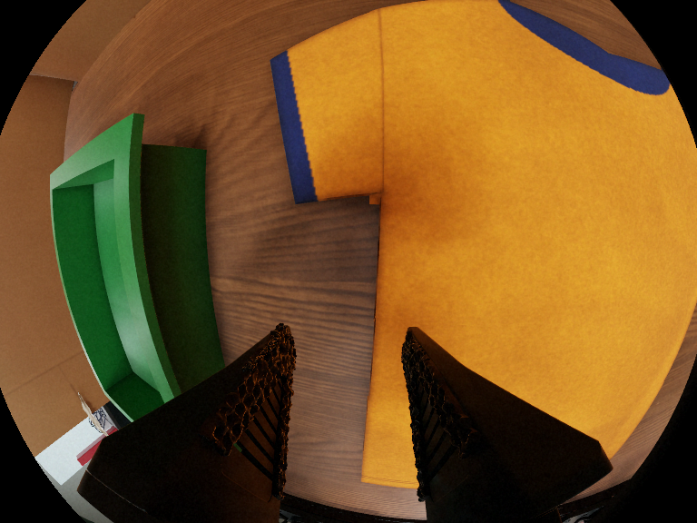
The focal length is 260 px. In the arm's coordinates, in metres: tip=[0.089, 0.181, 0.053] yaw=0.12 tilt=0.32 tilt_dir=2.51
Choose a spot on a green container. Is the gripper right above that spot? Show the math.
Green container: at (118, 221)
Spot straight below the gripper: (375, 289)
Gap right in the picture ~ -0.130 m
Gap up in the picture ~ 0.056 m
Picture right, in the arm's axes = (cos(yaw), sin(yaw)) = (cos(0.12), sin(0.12)) = (0.993, 0.120)
Picture up, in the arm's axes = (-sin(yaw), cos(yaw)) = (-0.120, 0.993)
Move = gap right * picture right + gap up * picture up = -0.130 * (0.993, 0.120) + 0.056 * (-0.120, 0.993) = (-0.136, 0.040) m
Target = tip + move = (0.089, 0.181) + (-0.136, 0.040) = (-0.047, 0.221) m
Distance to move = sqrt((-0.136)**2 + 0.040**2) = 0.142 m
Lined up (within 0.02 m)? 0.142 >= 0.02, so no
